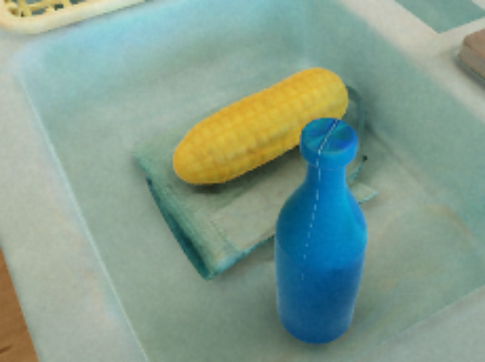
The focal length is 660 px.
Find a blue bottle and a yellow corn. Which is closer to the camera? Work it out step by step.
Blue bottle: pixel (315, 259), depth ≈ 21.9 cm
Yellow corn: pixel (273, 116), depth ≈ 29.8 cm
Comparison: 21.9 < 29.8
Closer to the camera: blue bottle
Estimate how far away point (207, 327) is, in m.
0.264
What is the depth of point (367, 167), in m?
0.329
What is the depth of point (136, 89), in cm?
35.8
